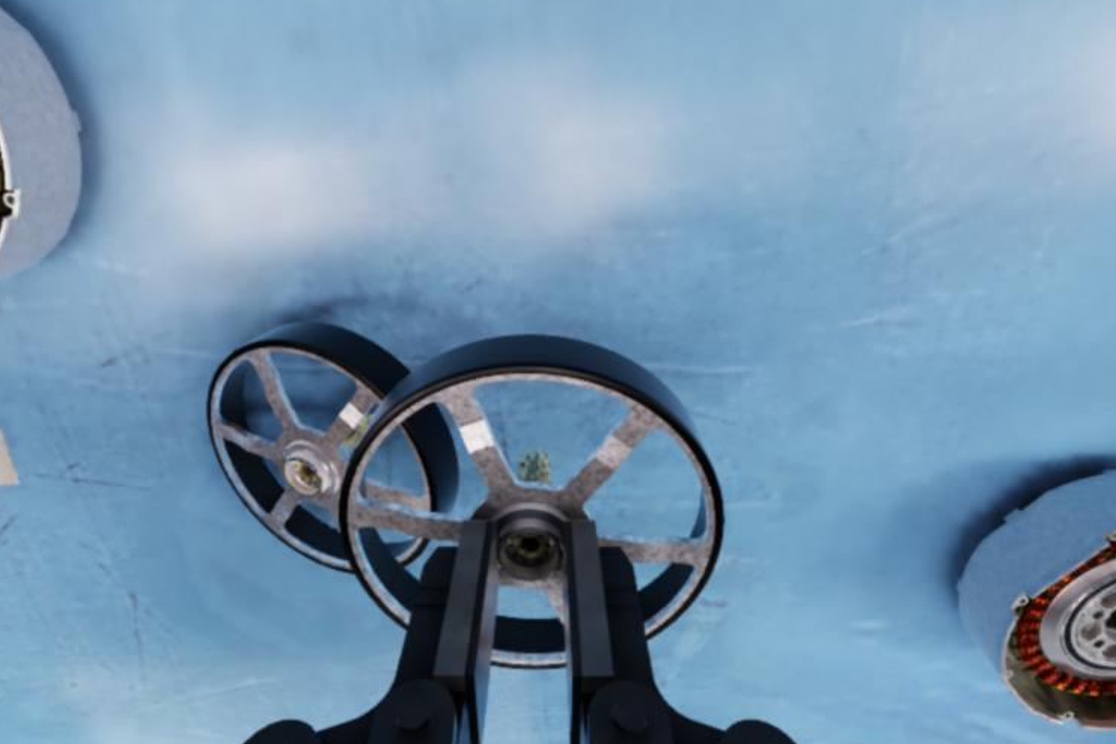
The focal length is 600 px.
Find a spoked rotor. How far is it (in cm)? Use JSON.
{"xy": [539, 527], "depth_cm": 12.9}
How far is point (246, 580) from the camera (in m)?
0.25
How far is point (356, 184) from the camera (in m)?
0.18
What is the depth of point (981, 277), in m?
0.19
